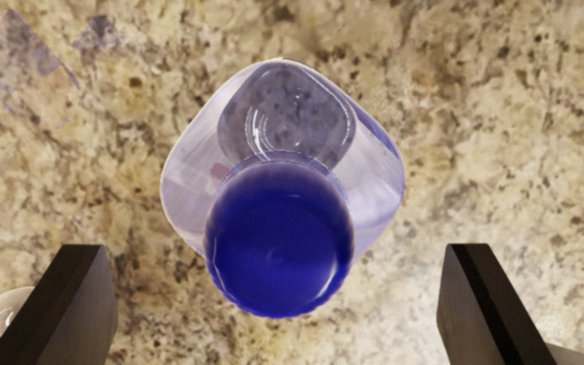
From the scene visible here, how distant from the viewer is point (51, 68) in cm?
26.7

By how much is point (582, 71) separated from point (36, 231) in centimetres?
30.5

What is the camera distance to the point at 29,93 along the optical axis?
0.270 meters

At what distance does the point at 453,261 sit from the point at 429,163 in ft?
0.620

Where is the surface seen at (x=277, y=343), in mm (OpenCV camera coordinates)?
(-9, 95, 305)

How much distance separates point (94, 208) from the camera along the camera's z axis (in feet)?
0.935

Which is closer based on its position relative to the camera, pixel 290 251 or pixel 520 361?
pixel 520 361

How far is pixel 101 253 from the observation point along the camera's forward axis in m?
0.099

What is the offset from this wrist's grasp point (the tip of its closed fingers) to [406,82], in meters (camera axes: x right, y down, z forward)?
(0.062, -0.069, 0.158)

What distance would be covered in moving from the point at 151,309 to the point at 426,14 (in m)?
0.222

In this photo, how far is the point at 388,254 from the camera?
29.2cm

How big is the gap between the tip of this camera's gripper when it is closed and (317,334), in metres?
0.207

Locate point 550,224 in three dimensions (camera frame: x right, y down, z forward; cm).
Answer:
(14.4, 2.3, 28.7)

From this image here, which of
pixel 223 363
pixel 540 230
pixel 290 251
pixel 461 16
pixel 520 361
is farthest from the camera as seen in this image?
pixel 223 363

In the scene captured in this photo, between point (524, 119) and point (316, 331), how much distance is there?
6.51 inches

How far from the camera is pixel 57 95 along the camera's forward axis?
0.886ft

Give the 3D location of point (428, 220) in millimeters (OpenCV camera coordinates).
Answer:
(76, 21, 287)

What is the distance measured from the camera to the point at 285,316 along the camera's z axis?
4.07 inches

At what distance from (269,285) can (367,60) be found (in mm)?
190

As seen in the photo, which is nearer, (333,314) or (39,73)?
(39,73)

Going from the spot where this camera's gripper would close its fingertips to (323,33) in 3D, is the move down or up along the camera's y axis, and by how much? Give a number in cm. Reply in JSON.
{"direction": "up", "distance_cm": 9.2}

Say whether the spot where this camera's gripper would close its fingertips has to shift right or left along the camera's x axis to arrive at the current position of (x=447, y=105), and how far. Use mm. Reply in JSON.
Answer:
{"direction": "right", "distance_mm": 84}

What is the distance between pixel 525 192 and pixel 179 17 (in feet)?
0.676

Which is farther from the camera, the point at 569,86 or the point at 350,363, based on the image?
the point at 350,363

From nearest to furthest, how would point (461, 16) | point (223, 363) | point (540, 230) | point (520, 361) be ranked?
point (520, 361) < point (461, 16) < point (540, 230) < point (223, 363)

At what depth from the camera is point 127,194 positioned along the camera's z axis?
0.283m

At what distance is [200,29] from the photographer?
10.32 inches
